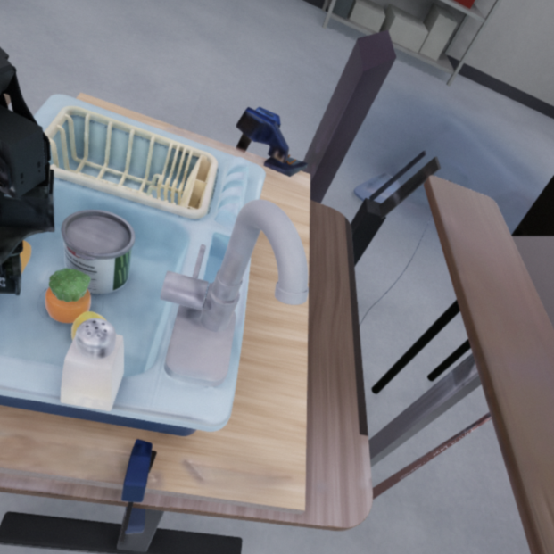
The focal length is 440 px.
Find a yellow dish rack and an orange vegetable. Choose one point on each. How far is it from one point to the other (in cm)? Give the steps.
Yellow dish rack: at (198, 192), depth ~ 54.0 cm
Orange vegetable: at (63, 288), depth ~ 39.2 cm
Difference in the image plane ~ 15.5 cm
Depth difference = 54.0 - 39.2 = 14.8 cm
Distance = sqrt(difference in the image plane**2 + depth difference**2) = sqrt(15.5**2 + 14.8**2) = 21.4 cm
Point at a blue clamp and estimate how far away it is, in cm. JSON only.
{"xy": [133, 517], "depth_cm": 40.0}
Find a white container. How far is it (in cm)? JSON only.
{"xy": [86, 365], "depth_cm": 28.8}
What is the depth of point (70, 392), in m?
0.31
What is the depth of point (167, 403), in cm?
35.2
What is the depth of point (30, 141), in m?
0.28
